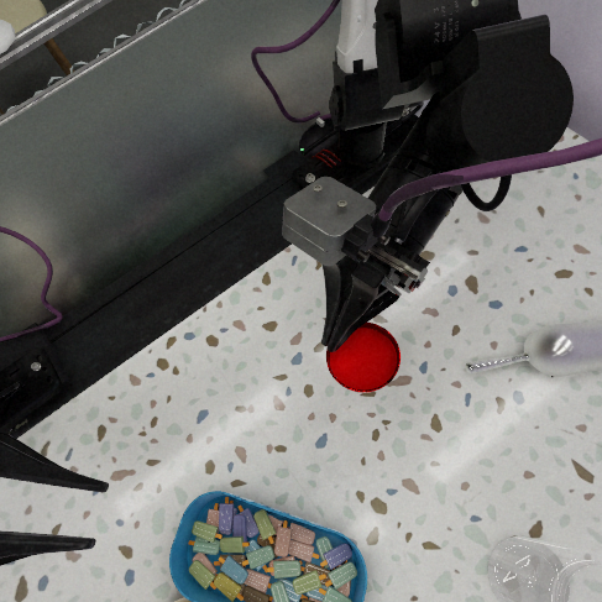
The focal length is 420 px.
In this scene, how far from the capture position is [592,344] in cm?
47.0

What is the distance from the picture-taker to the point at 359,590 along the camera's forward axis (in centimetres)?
38.7

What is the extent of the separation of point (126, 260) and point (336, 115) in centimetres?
34.1

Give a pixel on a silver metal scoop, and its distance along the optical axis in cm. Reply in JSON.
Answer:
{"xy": [556, 347], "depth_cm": 46.6}

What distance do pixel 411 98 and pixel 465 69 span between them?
0.263ft

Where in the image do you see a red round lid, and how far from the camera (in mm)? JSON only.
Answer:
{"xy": [375, 365], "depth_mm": 387}

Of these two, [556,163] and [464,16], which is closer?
[556,163]

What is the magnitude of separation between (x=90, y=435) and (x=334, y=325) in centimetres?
34.4

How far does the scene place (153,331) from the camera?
539 mm

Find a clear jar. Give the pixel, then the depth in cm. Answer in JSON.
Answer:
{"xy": [548, 580], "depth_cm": 31.0}

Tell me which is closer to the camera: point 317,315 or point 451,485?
point 451,485

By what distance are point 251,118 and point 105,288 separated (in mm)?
357

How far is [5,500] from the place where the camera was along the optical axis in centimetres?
45.8

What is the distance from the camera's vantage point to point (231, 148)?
663mm

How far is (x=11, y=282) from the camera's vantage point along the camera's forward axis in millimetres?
583

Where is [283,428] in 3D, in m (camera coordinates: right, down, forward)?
(-0.022, 0.150, 0.479)

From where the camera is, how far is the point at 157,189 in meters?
0.64

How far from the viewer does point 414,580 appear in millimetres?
408

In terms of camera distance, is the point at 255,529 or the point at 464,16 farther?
the point at 255,529

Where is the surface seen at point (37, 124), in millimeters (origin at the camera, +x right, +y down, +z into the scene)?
(-465, -310, 719)
